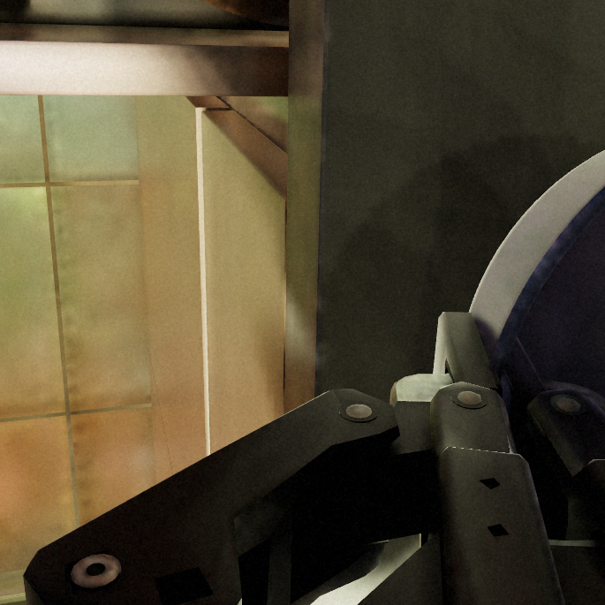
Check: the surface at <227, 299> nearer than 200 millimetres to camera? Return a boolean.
false
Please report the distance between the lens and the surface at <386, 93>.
~194 millimetres
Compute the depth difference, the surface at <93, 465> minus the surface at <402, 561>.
~1001 millimetres
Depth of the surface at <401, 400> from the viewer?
~135 millimetres
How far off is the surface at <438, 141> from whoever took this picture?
~202 millimetres
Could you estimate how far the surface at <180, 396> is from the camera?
~664 millimetres
